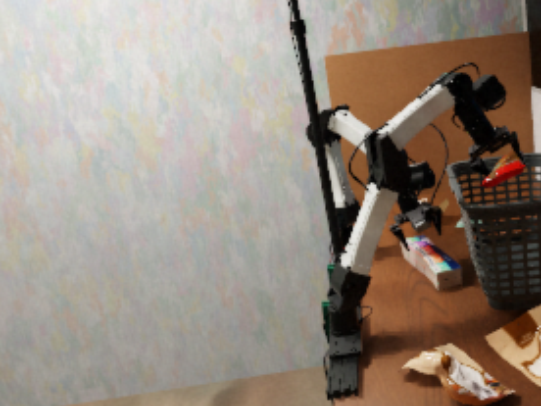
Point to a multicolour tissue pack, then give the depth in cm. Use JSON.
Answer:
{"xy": [442, 273], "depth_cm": 140.0}

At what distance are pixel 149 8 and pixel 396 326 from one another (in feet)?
5.11

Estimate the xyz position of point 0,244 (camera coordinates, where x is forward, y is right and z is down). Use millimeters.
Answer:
(2568, -1041, 152)

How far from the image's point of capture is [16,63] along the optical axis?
234.1 centimetres

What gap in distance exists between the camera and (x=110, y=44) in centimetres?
227.2

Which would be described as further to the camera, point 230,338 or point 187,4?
point 230,338

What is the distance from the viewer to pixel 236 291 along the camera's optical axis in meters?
2.51

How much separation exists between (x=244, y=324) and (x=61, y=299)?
0.75m

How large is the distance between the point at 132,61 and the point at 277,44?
0.56 m

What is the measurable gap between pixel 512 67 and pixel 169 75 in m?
1.34

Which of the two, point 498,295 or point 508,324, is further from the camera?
point 498,295

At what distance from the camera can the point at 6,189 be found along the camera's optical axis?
249.5 cm

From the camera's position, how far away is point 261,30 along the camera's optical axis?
7.147ft

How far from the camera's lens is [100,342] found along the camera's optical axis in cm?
265.0

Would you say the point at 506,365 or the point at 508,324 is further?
the point at 508,324

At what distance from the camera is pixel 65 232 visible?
8.270ft

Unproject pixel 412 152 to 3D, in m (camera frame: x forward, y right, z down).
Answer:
(2.179, 0.575, -0.204)

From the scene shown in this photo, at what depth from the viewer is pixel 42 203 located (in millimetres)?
2495
